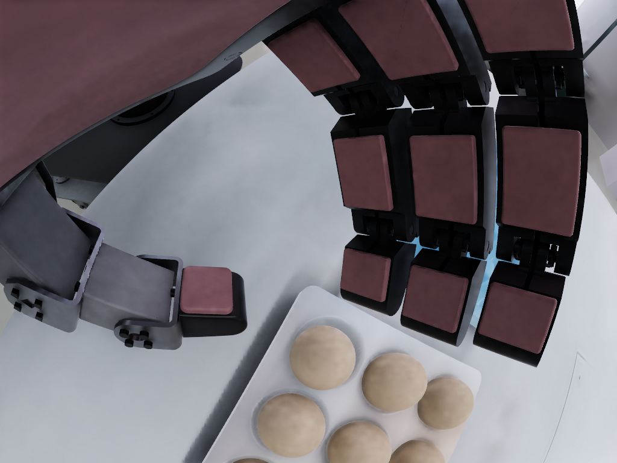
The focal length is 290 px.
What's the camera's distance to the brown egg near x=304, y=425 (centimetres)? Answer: ~12.9 cm
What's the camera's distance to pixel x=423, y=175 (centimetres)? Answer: ~9.2 cm
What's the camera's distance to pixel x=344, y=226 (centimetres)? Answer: ~24.1 cm
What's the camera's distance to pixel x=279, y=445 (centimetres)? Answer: ~12.4 cm
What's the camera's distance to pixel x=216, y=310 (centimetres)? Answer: ~10.0 cm
